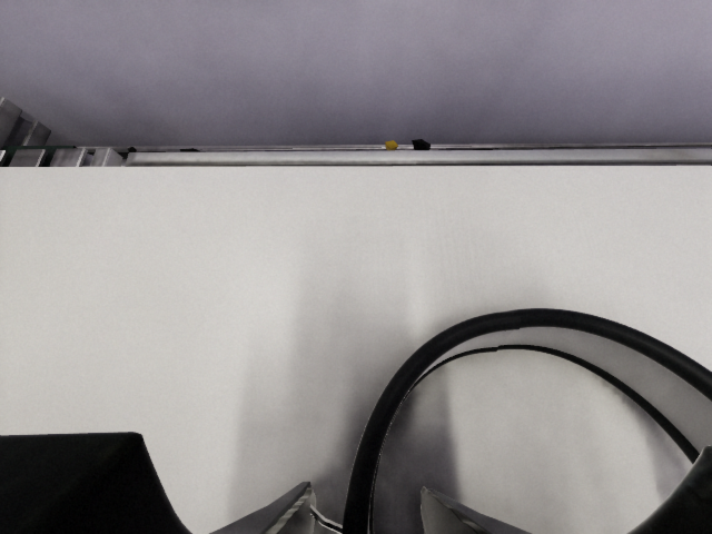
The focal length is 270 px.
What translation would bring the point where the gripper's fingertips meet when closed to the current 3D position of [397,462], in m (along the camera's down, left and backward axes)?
(0.002, -0.014, -0.014)

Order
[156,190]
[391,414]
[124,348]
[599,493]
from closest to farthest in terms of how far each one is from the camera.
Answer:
[391,414] < [599,493] < [124,348] < [156,190]

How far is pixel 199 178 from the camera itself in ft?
0.565

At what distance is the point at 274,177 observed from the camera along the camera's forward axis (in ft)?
0.563

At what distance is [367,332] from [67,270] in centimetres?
17.5

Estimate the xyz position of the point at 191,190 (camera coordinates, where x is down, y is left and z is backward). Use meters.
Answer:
(-0.048, 0.104, -0.169)

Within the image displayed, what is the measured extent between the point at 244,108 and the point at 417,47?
13.0 centimetres

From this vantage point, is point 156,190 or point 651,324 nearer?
point 651,324

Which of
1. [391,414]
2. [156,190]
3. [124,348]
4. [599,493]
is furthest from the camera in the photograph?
[156,190]

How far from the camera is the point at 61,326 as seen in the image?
0.467 ft

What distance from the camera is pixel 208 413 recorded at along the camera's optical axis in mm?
128

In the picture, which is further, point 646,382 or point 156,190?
point 156,190

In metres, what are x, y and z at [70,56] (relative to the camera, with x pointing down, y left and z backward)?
(-0.133, 0.180, -0.168)

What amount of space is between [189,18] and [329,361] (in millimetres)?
203

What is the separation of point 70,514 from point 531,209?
19.8 centimetres

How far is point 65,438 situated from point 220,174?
17.8cm

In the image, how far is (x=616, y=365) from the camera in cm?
11.8

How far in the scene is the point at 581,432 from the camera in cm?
12.4

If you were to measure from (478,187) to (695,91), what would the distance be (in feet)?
0.578

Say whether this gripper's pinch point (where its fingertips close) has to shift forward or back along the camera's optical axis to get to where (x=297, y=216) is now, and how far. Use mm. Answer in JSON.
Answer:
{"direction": "forward", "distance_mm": 55}

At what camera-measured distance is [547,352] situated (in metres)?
0.133

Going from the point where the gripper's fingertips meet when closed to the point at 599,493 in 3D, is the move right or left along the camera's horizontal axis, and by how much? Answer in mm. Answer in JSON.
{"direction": "right", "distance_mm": 101}

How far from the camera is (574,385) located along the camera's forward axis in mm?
130

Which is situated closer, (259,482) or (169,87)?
(259,482)

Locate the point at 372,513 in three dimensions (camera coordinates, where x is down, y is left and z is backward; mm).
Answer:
(94, -6, -101)

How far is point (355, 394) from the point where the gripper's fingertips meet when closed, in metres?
0.034

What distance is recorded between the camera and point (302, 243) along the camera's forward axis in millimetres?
157
